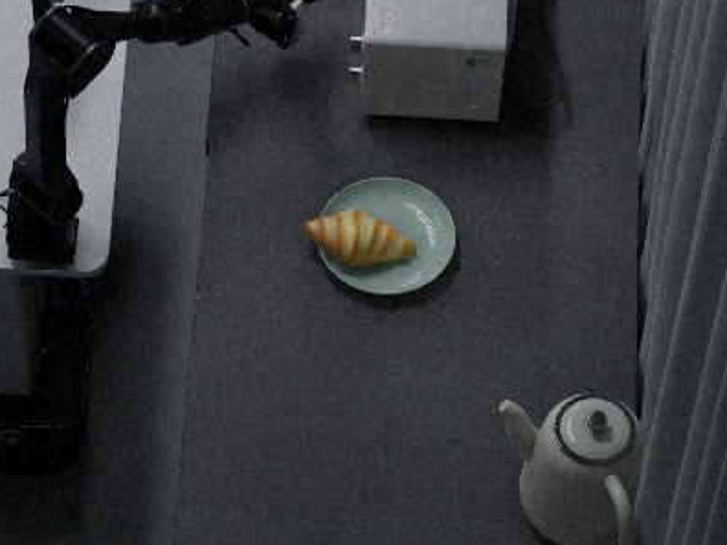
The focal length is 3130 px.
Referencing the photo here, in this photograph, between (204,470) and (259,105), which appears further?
(259,105)

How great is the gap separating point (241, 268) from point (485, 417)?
41.1cm

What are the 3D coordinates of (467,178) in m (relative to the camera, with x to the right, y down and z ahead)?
(0.148, -0.134, 4.473)

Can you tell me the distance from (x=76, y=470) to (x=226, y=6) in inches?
42.67

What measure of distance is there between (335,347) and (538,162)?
430mm

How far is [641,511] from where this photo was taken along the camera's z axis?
3.954 meters

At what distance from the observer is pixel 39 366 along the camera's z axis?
5114 mm

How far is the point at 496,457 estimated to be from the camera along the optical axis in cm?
422.7

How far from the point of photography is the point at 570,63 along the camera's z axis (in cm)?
459.0

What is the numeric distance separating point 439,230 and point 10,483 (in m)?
1.083

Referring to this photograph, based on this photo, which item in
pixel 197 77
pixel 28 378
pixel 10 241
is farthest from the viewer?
pixel 197 77

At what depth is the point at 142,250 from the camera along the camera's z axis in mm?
5398

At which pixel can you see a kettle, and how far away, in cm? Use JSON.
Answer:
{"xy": [573, 511], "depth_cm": 406.7}

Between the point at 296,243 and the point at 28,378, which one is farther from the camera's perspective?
the point at 28,378

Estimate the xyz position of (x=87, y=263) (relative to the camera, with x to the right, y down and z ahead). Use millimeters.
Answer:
(-396, -13, 4488)

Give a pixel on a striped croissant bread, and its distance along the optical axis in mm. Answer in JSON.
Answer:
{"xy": [375, 237], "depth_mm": 4350}

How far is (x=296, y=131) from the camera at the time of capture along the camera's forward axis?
4.509 m

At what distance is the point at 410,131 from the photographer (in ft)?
14.814

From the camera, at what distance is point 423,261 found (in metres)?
4.390
